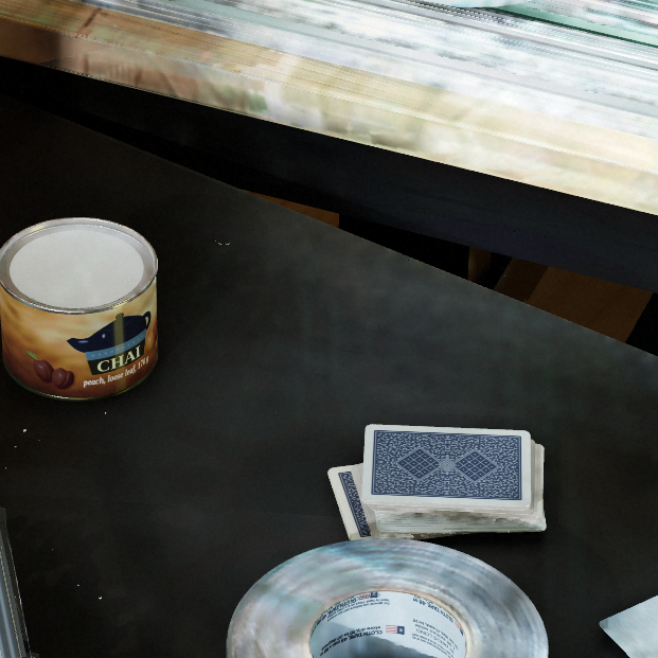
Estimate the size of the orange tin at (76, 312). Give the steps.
Physical size ≈ 10.6 cm
Edge pixels: (76, 217), (76, 401)
Size in the image = 401 − 217 = 184 px
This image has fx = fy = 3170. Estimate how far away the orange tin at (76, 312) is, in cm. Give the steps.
Depth = focal length × physical size / size in the image = 3170 × 10.6 / 184 = 182.6 cm
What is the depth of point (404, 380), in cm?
175.5
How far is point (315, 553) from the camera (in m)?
1.570
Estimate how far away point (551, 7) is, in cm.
192.5
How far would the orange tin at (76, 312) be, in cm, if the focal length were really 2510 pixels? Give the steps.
Depth = focal length × physical size / size in the image = 2510 × 10.6 / 184 = 144.6 cm
